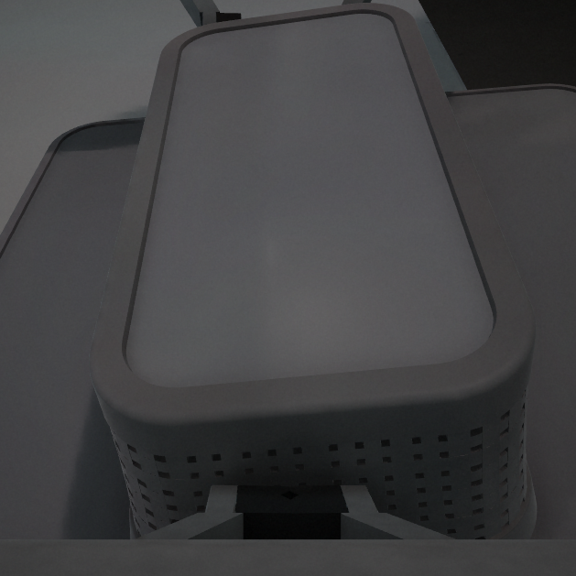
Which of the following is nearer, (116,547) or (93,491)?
(116,547)

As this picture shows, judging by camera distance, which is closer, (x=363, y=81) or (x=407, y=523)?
(x=407, y=523)

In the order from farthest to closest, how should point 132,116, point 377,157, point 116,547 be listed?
point 132,116
point 377,157
point 116,547

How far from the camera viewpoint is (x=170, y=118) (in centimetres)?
20.2

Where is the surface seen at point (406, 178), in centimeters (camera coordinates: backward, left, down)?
(-16.8, -2.8, -2.6)

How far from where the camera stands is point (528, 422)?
0.640 ft

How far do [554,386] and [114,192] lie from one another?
0.193 metres

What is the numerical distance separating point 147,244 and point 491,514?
0.094 meters

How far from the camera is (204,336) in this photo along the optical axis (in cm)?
13.8

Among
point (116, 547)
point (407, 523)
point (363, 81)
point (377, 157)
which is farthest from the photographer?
point (363, 81)

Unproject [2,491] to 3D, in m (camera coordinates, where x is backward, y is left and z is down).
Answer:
(-0.192, 0.079, 0.056)

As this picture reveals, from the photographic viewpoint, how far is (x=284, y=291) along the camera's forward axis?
0.145 meters

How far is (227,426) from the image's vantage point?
0.124m

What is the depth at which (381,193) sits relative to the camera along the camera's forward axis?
164mm

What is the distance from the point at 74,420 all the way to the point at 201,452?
9.4 centimetres

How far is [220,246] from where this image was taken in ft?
0.516

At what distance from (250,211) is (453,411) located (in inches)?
2.73

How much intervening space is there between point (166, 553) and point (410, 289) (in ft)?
0.258

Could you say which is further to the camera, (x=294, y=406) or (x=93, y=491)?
(x=93, y=491)

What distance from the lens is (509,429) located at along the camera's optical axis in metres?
0.133

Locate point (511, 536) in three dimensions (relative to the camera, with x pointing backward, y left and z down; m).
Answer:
(-0.152, -0.047, 0.052)

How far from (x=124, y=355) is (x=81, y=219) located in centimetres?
16.8

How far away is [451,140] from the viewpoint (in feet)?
0.572
